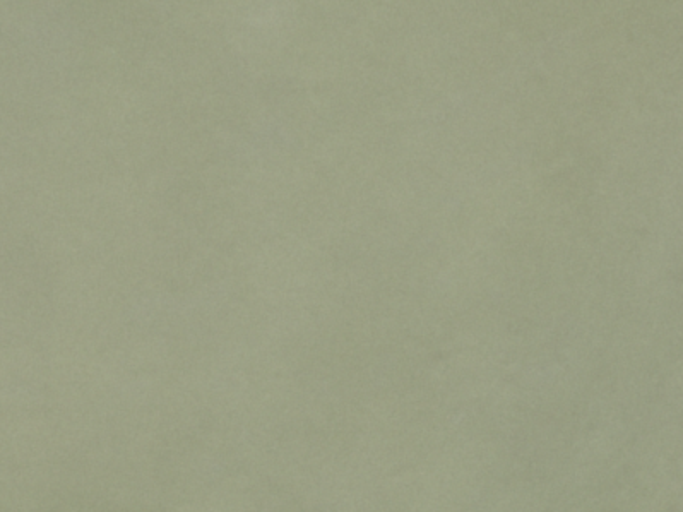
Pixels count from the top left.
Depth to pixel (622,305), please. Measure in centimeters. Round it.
22 cm
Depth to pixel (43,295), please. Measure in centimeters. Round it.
14 cm
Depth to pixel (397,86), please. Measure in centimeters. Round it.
17 cm
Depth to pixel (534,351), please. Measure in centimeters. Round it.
21 cm
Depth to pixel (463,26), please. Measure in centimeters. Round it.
17 cm
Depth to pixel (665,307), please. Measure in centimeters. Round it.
23 cm
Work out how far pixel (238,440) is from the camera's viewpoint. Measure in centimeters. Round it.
17 cm
